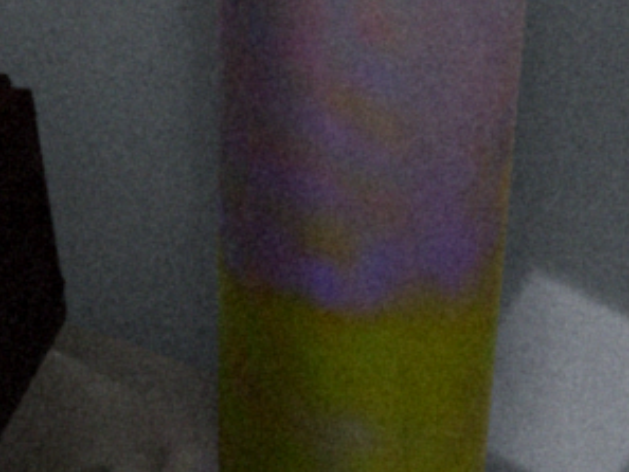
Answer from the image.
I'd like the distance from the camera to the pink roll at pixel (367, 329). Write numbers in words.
Nine centimetres.
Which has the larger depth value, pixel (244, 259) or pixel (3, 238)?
Pixel (244, 259).
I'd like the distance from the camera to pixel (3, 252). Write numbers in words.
Seven centimetres.
